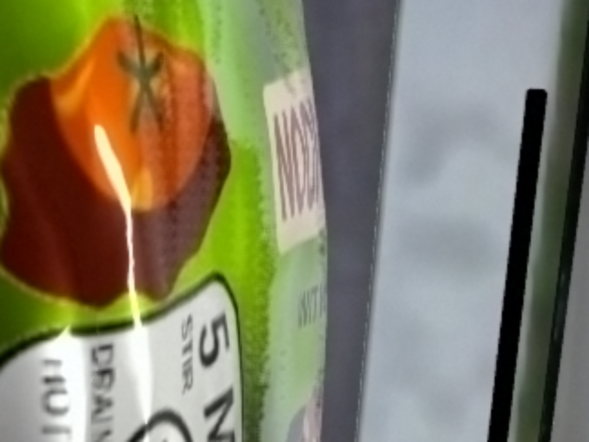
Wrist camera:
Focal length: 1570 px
I want to know how far the spot at (48, 33) is from the spot at (282, 60). Report lengths in cm. Answer: 7.0 cm
I want to know how far the spot at (269, 102) is from the spot at (40, 342). Report lengths in cm. Answer: 5.6 cm
I want to know how far the spot at (91, 293) is from the spot at (409, 166). Report lengths in cm. Answer: 12.1 cm
How much farther from the viewer is the spot at (282, 60) than the spot at (48, 33)? Report lengths in cm. Answer: 6.8 cm
Depth to the spot at (409, 166), please. Report lengths in cm. Answer: 24.5 cm
